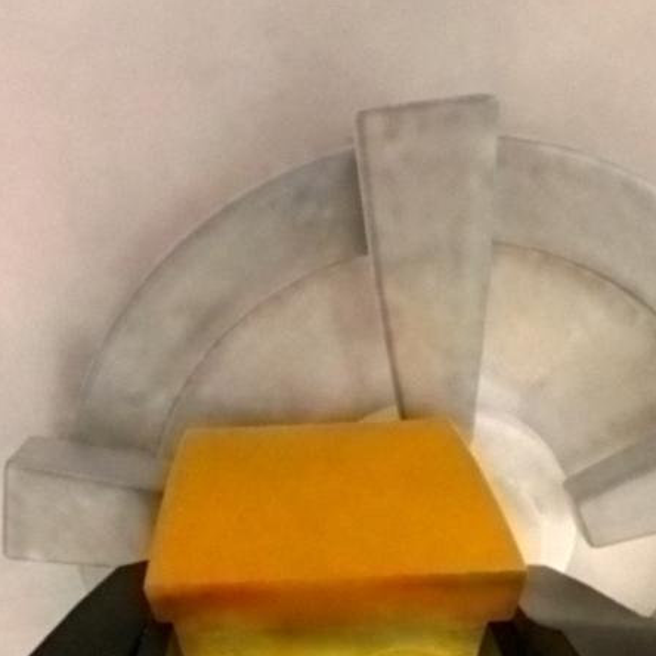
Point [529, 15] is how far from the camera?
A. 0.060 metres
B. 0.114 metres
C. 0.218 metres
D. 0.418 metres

B. 0.114 metres

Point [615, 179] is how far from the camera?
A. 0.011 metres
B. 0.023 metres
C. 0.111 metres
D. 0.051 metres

C. 0.111 metres

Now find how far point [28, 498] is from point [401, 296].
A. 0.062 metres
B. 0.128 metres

A. 0.062 metres

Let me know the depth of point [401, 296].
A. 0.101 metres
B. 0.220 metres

A. 0.101 metres

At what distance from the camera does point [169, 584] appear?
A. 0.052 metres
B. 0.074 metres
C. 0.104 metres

B. 0.074 metres

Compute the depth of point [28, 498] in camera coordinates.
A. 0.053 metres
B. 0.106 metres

B. 0.106 metres

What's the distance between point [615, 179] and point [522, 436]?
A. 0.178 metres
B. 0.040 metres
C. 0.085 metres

B. 0.040 metres

